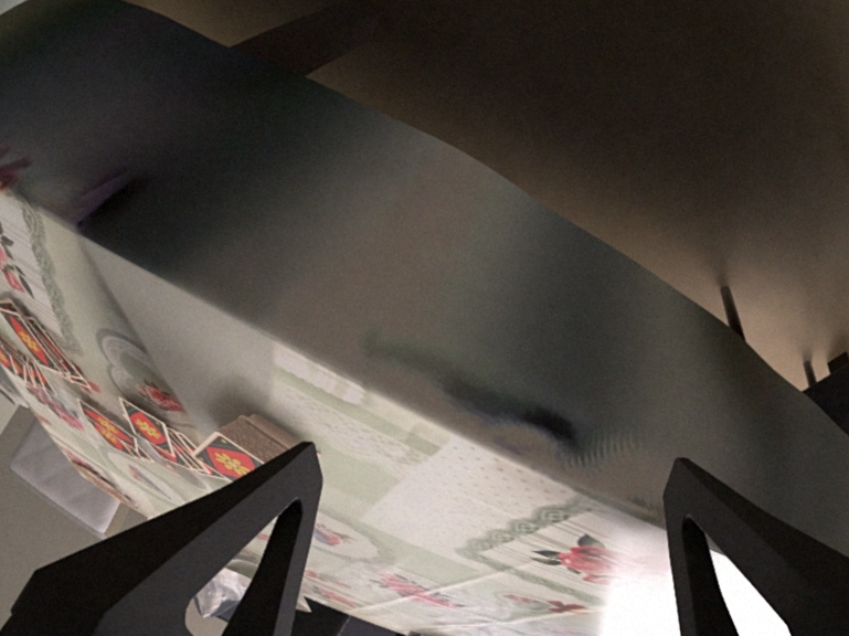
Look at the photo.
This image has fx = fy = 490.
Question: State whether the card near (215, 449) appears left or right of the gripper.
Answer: left

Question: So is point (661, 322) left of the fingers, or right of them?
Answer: right

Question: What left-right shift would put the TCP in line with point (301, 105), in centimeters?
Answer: 16.5 cm left

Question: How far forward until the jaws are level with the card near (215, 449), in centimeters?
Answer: 13.3 cm

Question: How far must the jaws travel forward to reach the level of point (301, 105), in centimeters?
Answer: 31.3 cm

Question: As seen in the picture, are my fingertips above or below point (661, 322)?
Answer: below

